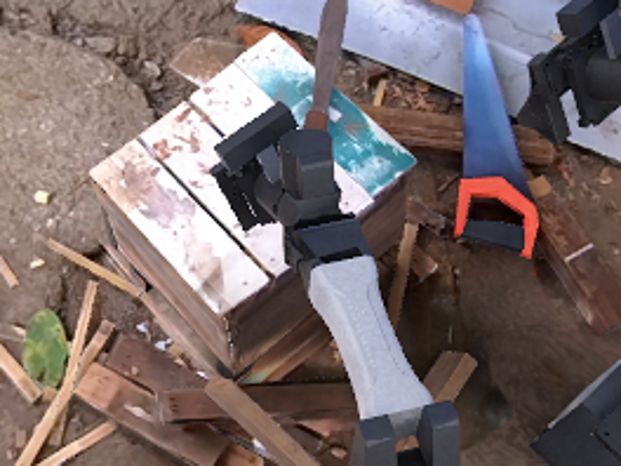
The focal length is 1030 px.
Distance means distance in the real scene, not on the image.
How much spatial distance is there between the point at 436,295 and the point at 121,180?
0.592 metres

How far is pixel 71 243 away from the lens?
66.05 inches

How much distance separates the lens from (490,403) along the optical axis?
1638 millimetres

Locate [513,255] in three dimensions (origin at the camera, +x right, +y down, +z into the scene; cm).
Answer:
(33.7, 3.9, 176.0)

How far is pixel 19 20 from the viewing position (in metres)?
1.897

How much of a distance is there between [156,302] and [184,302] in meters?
0.241

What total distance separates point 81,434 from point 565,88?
0.874m

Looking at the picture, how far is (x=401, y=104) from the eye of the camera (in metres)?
1.867

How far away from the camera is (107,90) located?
1.820m

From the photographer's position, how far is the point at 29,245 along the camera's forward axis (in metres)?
1.662

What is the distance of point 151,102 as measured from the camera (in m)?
1.830

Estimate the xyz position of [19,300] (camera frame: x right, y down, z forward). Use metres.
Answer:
(-0.467, 0.107, 1.616)

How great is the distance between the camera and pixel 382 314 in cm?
100.4

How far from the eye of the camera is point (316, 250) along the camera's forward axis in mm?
1050

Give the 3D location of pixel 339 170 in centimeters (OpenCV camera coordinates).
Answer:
(3.8, -8.2, 139.3)
